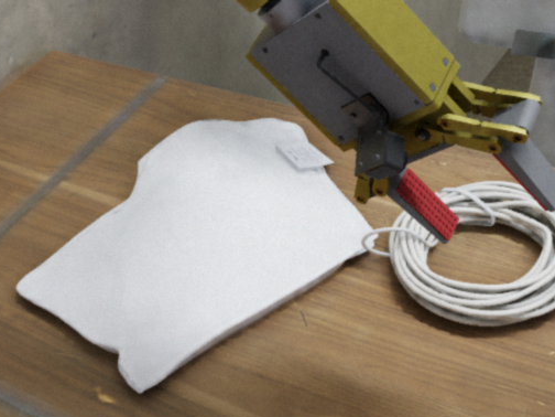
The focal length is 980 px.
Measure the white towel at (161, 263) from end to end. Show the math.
Physical size ≈ 32.2 cm
Edges: (69, 325), (324, 155)
Size in the image = √((324 − 69)² + (325 − 155)²) = 306 px
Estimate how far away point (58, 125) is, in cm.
120.9
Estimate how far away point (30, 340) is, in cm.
94.8
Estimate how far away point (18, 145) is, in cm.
119.5
